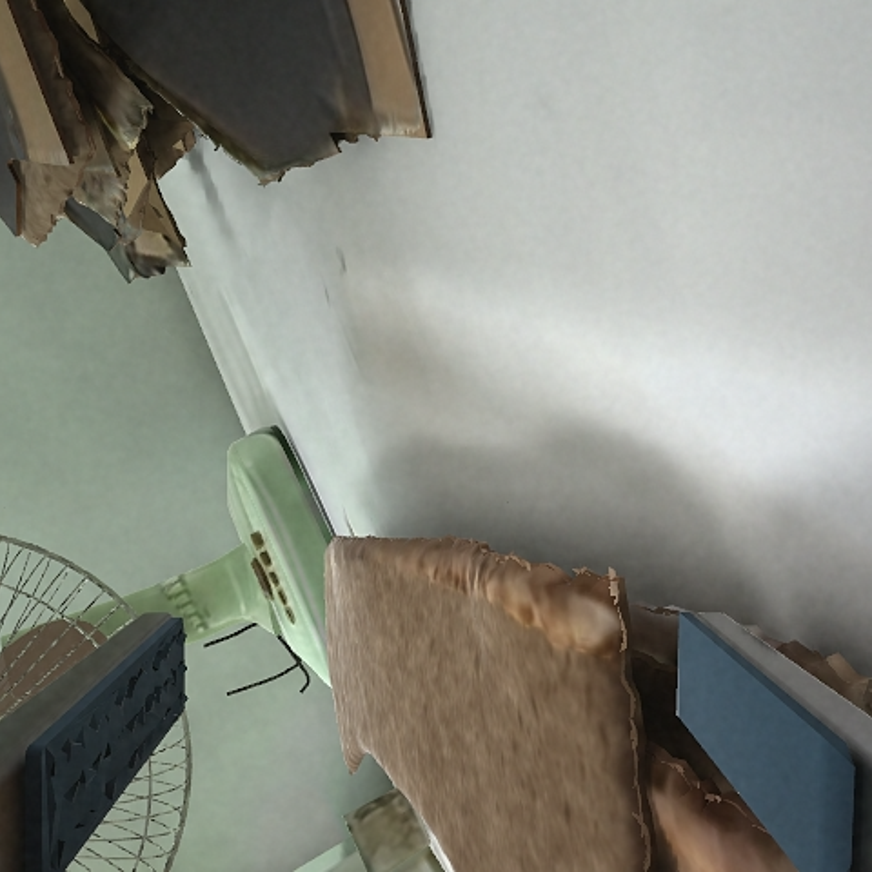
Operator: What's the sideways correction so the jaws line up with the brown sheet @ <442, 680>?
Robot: 0.004 m right.
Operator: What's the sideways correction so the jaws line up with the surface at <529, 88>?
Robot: 0.019 m right.
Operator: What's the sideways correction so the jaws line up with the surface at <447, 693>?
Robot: 0.006 m right.
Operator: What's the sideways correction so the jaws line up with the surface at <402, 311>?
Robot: 0.009 m left.
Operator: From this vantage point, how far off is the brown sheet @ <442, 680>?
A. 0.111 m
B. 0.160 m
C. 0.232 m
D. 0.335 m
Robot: C.
